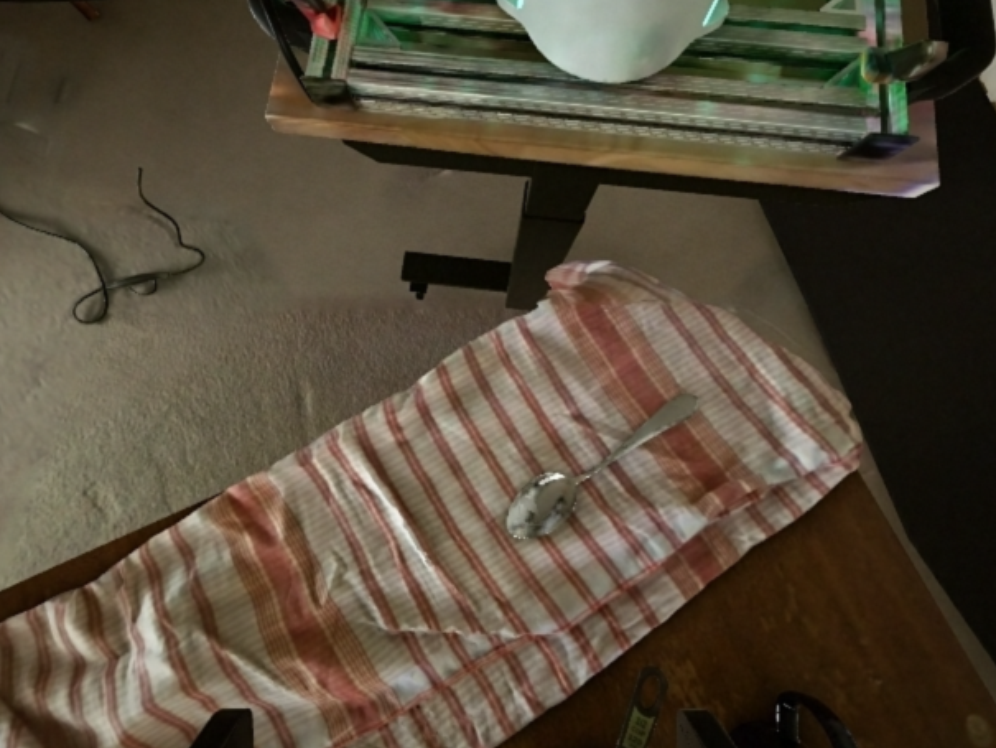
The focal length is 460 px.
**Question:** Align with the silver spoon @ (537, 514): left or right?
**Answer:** Looks like right.

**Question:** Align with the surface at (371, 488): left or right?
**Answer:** Looks like left.

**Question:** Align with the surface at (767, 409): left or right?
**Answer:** Looks like right.

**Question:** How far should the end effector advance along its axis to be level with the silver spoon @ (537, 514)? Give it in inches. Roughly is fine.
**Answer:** 11 inches or so.

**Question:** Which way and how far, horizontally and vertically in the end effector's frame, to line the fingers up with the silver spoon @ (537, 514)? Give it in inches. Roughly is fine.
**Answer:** The gripper should go 2 inches to the right and 2 inches down.

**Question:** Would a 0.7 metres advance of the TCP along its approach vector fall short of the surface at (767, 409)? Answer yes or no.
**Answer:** no

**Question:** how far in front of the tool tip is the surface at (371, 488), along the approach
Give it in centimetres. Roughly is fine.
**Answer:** About 30 centimetres.

